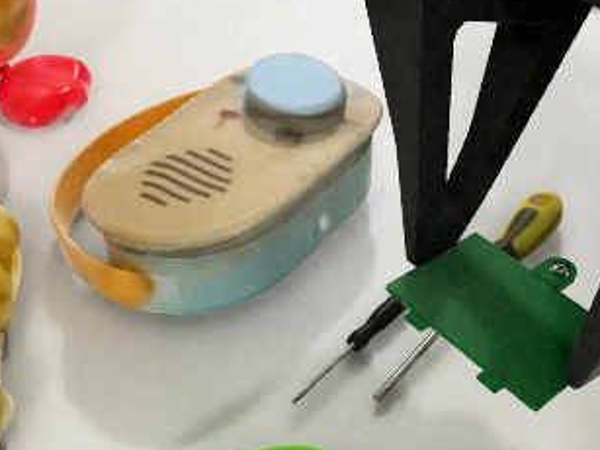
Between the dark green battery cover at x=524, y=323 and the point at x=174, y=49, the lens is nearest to the dark green battery cover at x=524, y=323.
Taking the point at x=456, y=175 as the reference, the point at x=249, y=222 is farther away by 82 mm.
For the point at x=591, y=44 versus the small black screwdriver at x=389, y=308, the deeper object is the point at x=591, y=44.
